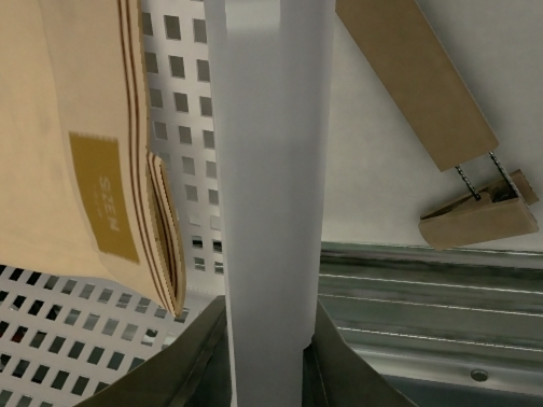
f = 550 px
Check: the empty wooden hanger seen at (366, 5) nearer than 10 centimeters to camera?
No.

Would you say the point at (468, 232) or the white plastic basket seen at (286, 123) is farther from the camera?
The point at (468, 232).

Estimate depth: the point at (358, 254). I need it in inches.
13.4 inches.

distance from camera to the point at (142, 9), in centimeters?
18.8 centimeters.

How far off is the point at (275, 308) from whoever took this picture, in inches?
3.9 inches.

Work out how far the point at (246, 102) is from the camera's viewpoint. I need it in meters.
0.074 meters.

